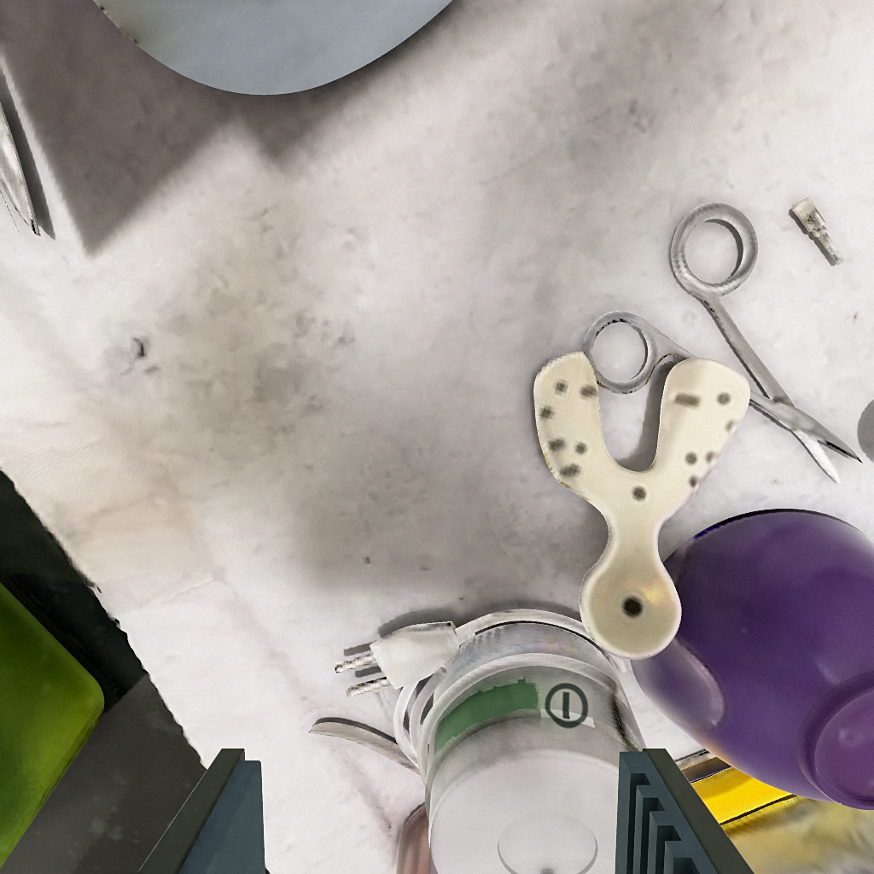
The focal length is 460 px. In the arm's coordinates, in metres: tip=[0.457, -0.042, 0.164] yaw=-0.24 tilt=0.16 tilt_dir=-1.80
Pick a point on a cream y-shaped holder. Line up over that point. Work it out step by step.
Cream y-shaped holder: pixel (694, 423)
Where the gripper would land: (438, 510)
Offset right in the picture ~ 0.087 m
Offset up in the picture ~ 0.041 m
Picture right, in the arm's axes = (cos(yaw), sin(yaw)) = (cos(-0.24), sin(-0.24)) = (0.971, -0.238)
Picture up, in the arm's axes = (-sin(yaw), cos(yaw)) = (0.238, 0.971)
Move = offset right * picture right + offset up * picture up = 0.087 * (0.971, -0.238) + 0.041 * (0.238, 0.971) = (0.094, 0.019) m
New position = tip + move = (0.457, -0.042) + (0.094, 0.019) = (0.551, -0.023) m
Length of the move = sqrt(0.094**2 + 0.019**2) = 0.096 m
Already lined up (within 0.02 m)? 0.096 >= 0.02, so no
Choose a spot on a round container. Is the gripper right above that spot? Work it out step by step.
Round container: pixel (498, 669)
Where the gripper would land: (438, 510)
Offset right in the picture ~ 0.021 m
Offset up in the picture ~ -0.049 m
Picture right, in the arm's axes = (cos(yaw), sin(yaw)) = (cos(-0.24), sin(-0.24)) = (0.971, -0.238)
Picture up, in the arm's axes = (-sin(yaw), cos(yaw)) = (0.238, 0.971)
Move = offset right * picture right + offset up * picture up = 0.021 * (0.971, -0.238) + (-0.049) * (0.238, 0.971) = (0.009, -0.053) m
New position = tip + move = (0.457, -0.042) + (0.009, -0.053) = (0.466, -0.095) m
Length of the move = sqrt(0.009**2 + (-0.053)**2) = 0.054 m
Lined up (within 0.02 m)? 0.054 >= 0.02, so no
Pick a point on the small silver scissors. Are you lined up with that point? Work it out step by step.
Small silver scissors: pixel (779, 407)
Where the gripper would land: (438, 510)
Offset right in the picture ~ 0.126 m
Offset up in the picture ~ 0.043 m
Picture right, in the arm's axes = (cos(yaw), sin(yaw)) = (cos(-0.24), sin(-0.24)) = (0.971, -0.238)
Picture up, in the arm's axes = (-sin(yaw), cos(yaw)) = (0.238, 0.971)
Move = offset right * picture right + offset up * picture up = 0.126 * (0.971, -0.238) + 0.043 * (0.238, 0.971) = (0.133, 0.012) m
New position = tip + move = (0.457, -0.042) + (0.133, 0.012) = (0.590, -0.030) m
Length of the move = sqrt(0.133**2 + 0.012**2) = 0.134 m
Lined up (within 0.02 m)? 0.134 >= 0.02, so no
